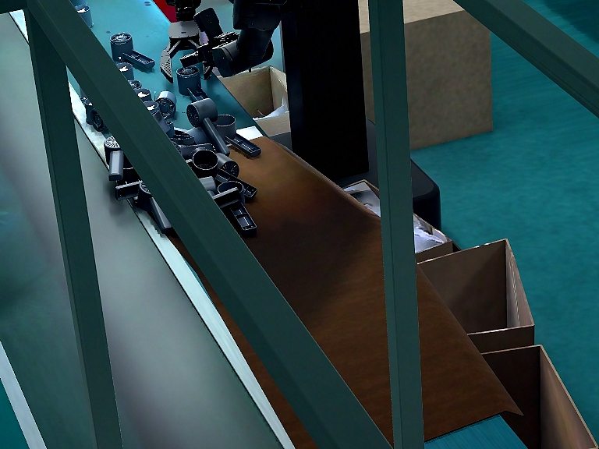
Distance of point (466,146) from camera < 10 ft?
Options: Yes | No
No
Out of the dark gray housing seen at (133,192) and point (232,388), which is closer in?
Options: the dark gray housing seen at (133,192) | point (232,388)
point (232,388)
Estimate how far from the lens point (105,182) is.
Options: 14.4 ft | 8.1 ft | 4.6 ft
14.4 ft
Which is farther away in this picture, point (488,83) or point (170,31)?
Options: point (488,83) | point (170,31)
point (488,83)
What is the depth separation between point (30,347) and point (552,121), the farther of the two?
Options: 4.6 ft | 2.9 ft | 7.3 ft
7.3 ft
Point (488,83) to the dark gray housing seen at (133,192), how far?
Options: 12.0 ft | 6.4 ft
6.4 ft
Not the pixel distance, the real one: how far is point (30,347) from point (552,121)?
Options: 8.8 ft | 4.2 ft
8.8 ft
